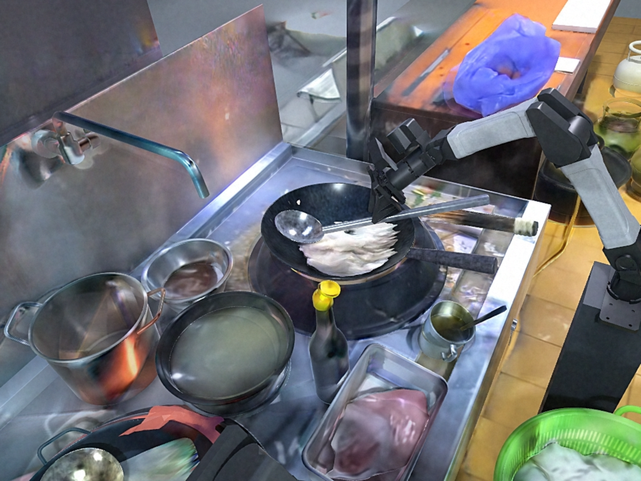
- the long silver metal ladle at (306, 232) to the surface at (136, 339) dist: 49 cm
- direct distance the surface at (516, 61)–the plastic bag at (500, 82): 10 cm
- camera proximity the tall steel stock pot at (84, 339) vs the plastic bag at (500, 82): the tall steel stock pot
- true distance the tall steel stock pot at (84, 339) to the surface at (252, 373): 42 cm
- the surface at (360, 29) distance from viewpoint: 150 cm
- the long silver metal ladle at (306, 232) vs the surface at (516, 61) closest: the long silver metal ladle at (306, 232)
- which nearer the surface at (87, 68) or the surface at (252, 373): the surface at (252, 373)
- depth margin the surface at (541, 85) over the surface at (136, 339): 45 cm
